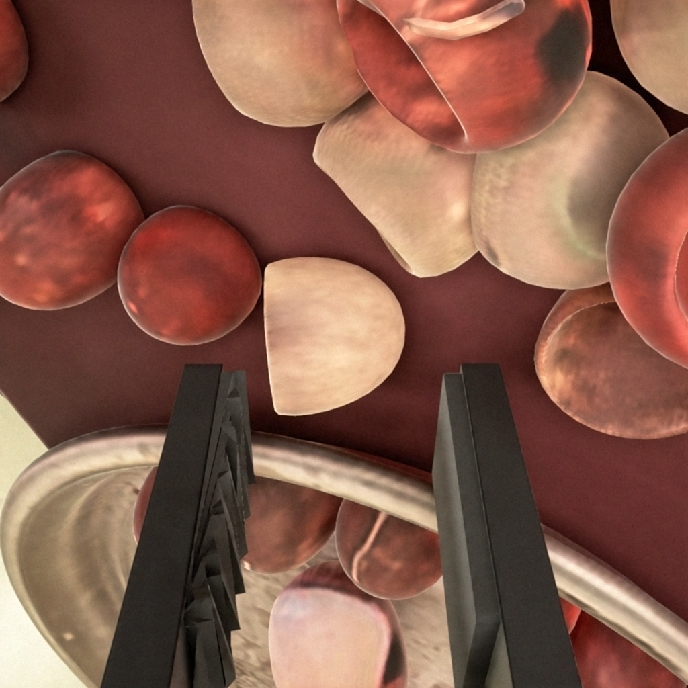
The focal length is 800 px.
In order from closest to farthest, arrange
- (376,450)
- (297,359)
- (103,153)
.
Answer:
(297,359)
(103,153)
(376,450)

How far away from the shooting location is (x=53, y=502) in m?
0.233

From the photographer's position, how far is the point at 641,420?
0.446 ft

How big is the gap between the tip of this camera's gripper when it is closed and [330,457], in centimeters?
2.5

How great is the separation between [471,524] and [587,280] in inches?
1.51

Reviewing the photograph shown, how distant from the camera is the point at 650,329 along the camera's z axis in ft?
0.312

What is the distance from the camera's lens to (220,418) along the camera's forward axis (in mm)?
125

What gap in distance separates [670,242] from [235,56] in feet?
0.202

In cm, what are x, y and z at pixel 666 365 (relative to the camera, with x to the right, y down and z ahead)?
(5.5, 0.4, 13.8)

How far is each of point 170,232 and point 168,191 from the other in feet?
0.043

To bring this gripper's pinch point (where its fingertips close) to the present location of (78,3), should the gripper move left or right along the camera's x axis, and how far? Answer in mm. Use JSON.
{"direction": "left", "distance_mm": 50}

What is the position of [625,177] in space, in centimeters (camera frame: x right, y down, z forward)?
(3.7, -2.2, 10.5)

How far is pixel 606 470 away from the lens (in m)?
0.174

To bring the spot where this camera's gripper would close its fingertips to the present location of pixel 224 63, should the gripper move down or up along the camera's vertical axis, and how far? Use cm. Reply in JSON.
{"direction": "up", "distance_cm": 5.3}

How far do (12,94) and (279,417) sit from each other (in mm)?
97

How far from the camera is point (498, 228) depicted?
111 millimetres

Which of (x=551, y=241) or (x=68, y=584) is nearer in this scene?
(x=551, y=241)

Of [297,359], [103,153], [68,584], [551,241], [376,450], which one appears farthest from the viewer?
[68,584]

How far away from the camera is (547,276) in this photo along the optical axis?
0.115m

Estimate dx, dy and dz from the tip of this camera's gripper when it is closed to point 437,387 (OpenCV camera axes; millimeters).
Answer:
(21, -5, 34)

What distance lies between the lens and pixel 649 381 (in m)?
0.139

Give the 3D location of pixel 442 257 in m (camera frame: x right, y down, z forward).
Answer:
(0.015, -0.013, 0.121)

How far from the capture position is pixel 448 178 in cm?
11.3

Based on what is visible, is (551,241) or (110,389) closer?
(551,241)

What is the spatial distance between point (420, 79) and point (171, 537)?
7.2 centimetres

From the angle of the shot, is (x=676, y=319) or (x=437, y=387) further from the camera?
(x=437, y=387)
